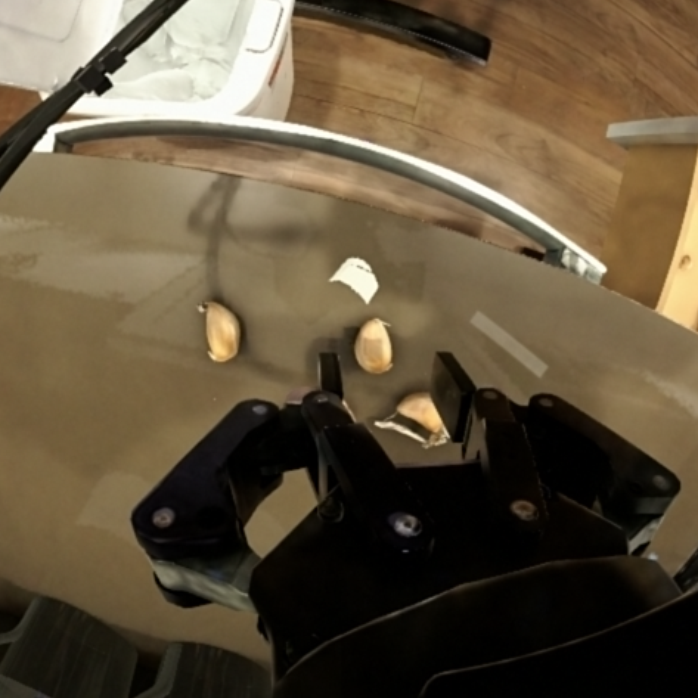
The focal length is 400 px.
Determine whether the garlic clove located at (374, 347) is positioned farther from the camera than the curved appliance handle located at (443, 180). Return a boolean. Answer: false
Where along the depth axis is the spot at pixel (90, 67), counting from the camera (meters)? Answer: 0.062
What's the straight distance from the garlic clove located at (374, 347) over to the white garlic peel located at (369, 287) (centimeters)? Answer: 3.2
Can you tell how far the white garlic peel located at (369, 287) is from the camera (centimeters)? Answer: 20.9
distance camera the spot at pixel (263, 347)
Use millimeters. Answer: 221
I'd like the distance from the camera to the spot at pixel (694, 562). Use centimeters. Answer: 39.9
